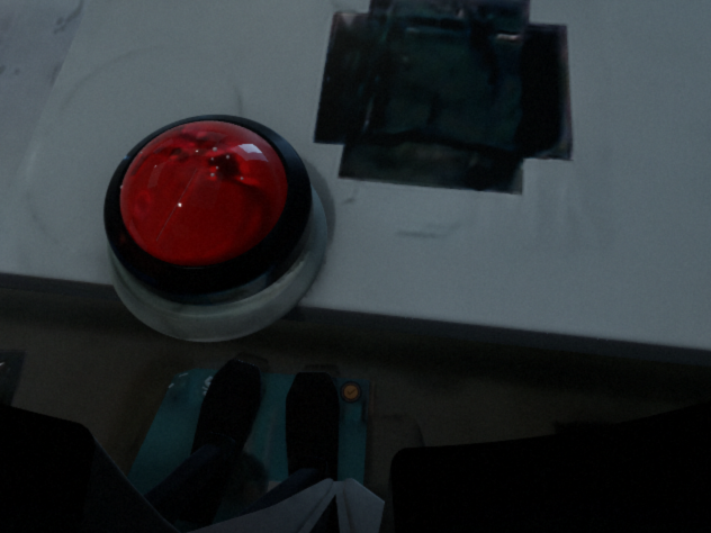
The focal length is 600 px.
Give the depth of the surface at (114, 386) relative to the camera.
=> 1039 mm
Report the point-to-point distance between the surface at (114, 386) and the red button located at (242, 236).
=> 880 mm
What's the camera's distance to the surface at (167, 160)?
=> 269 mm
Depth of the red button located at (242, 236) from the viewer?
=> 271 mm
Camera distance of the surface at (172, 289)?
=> 275 mm
